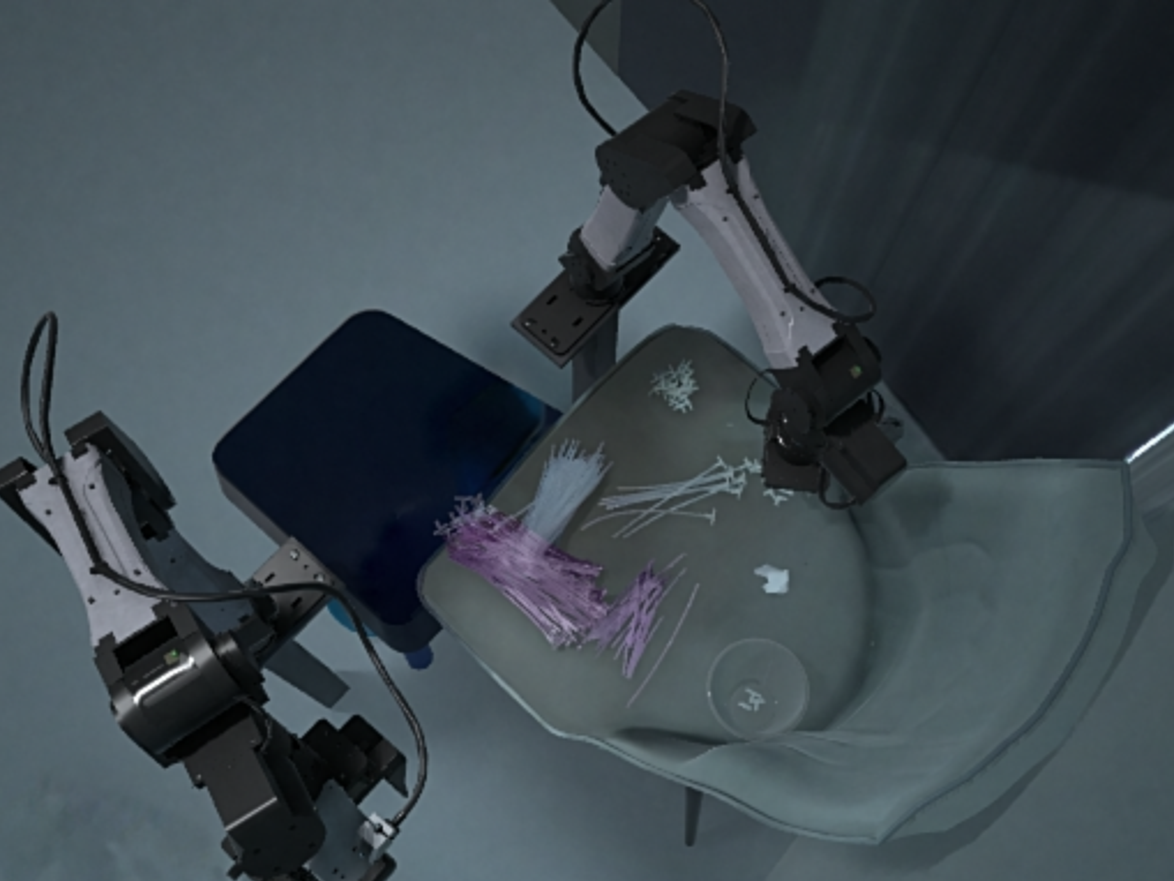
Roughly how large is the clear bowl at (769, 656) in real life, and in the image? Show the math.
Physical size ≈ 11.1 cm
Edge pixels: (741, 641), (774, 737)
Size in the image = √((774 − 741)² + (737 − 641)²) = 102 px
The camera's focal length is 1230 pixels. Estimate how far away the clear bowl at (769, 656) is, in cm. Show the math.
Depth = focal length × physical size / size in the image = 1230 × 11.1 / 102 = 133.9 cm
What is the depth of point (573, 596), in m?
1.307
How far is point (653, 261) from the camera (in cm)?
144.5
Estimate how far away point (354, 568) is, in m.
1.448
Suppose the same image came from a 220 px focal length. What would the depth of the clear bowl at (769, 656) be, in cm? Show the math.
Depth = focal length × physical size / size in the image = 220 × 11.1 / 102 = 23.9 cm
